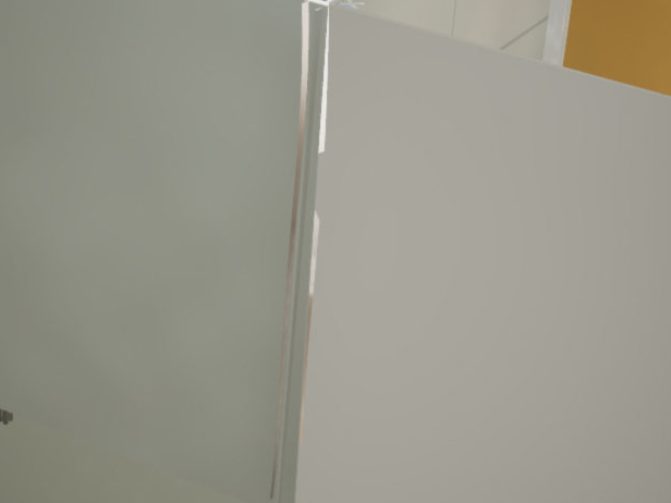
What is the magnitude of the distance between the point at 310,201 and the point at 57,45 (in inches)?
22.74

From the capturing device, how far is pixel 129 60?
3.97 metres

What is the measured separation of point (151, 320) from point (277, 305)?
0.30 meters

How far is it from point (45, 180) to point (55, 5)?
36.0 cm

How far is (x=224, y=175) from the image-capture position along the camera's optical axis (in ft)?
13.00

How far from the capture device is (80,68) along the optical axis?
158.83 inches

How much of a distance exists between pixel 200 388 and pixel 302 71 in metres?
0.73

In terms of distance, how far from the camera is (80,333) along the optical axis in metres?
4.28

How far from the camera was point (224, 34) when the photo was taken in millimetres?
3846

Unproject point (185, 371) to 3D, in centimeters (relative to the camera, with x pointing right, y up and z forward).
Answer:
(-28.8, -23.1, 418.3)

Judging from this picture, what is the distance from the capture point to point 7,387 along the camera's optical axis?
14.546 feet

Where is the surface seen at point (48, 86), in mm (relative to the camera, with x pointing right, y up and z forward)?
(-539, 310, 4088)

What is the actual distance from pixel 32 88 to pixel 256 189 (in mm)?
502

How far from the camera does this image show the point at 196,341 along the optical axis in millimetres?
4141

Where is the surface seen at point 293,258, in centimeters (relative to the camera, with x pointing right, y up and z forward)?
(-7.6, -1.3, 395.5)

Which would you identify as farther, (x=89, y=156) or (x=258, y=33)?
(x=89, y=156)

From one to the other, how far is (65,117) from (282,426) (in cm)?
71.1

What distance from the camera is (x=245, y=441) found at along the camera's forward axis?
13.692 feet

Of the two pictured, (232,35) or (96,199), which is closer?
(232,35)

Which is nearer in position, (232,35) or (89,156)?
(232,35)

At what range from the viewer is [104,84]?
4021mm
